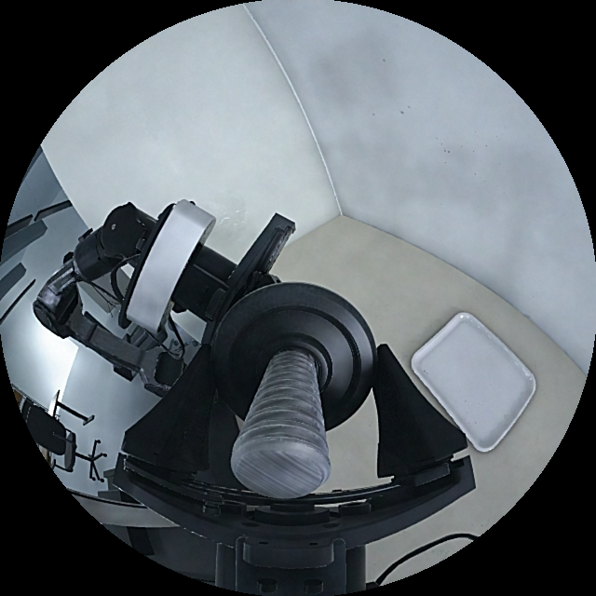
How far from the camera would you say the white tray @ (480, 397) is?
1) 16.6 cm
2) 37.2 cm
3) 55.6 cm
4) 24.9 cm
4

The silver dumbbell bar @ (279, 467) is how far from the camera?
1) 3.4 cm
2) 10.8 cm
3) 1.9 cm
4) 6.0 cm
1

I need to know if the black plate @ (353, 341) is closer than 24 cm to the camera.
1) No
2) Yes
2

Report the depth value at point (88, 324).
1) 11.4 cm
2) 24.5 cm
2

